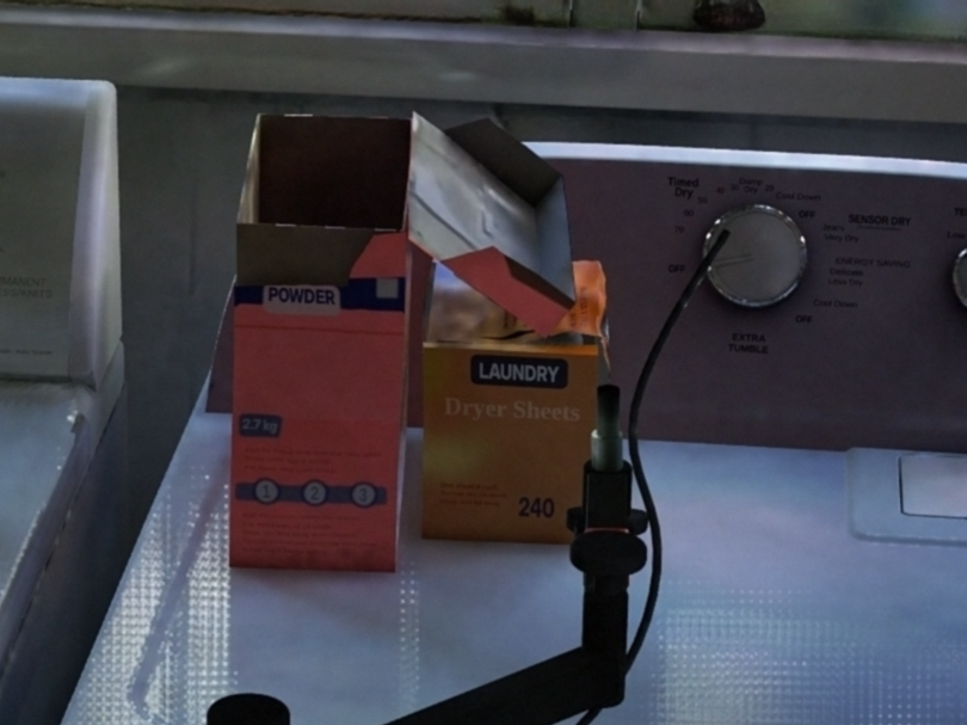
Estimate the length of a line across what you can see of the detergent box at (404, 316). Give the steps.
Real span ~ 25.3 cm
Endpoints: (400, 511), (409, 118)
Span in the image = sqrt((409 - 400)**2 + (511 - 118)**2) = 393 px
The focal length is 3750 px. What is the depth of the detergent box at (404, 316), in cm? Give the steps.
Distance = focal length * real span / span in the image = 3750 * 25.3 / 393 = 241.4 cm
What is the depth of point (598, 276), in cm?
237.0
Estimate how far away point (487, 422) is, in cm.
227.5
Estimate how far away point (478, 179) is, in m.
2.366
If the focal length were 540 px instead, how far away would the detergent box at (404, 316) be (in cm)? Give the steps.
Distance = focal length * real span / span in the image = 540 * 25.3 / 393 = 34.8 cm
